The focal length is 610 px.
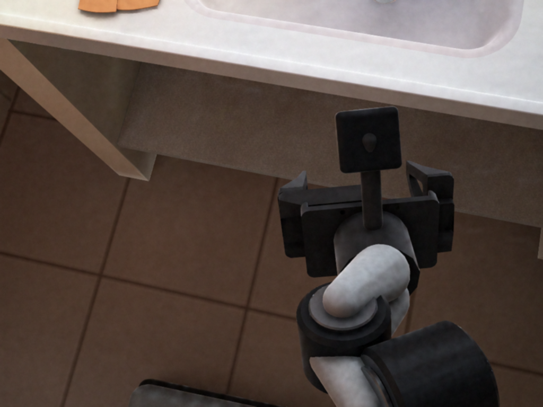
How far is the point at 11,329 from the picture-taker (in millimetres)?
1651

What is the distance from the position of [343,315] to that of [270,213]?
4.296ft

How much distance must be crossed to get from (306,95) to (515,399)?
902mm

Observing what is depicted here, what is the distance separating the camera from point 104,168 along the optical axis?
1.746 metres

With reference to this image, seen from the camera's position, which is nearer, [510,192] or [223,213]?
[510,192]

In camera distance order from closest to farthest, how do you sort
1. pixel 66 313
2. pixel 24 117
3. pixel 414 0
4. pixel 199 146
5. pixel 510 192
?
pixel 414 0, pixel 510 192, pixel 199 146, pixel 66 313, pixel 24 117

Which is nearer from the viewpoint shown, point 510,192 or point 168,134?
point 510,192

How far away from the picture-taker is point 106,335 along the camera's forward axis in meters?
1.624

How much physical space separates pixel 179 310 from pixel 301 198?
1.222 m

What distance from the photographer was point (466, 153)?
4.485 ft

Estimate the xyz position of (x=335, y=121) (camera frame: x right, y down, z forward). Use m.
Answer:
(0.043, -0.056, 0.413)

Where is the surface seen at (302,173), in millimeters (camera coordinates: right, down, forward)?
(27, -26, 533)

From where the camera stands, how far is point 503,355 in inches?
59.90

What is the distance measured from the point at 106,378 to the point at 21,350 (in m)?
0.250

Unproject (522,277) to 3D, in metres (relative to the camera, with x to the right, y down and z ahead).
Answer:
(0.645, 0.190, 1.565)

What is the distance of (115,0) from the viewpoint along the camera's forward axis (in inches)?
33.29

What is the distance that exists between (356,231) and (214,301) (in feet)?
4.033

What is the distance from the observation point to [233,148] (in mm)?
1421

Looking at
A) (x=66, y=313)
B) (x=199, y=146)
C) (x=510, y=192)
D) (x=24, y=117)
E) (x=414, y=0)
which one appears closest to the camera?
(x=414, y=0)

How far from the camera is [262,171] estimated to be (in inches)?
55.15

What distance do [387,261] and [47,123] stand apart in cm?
160.9

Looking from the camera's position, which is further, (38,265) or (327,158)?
(38,265)

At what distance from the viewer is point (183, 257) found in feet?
5.442
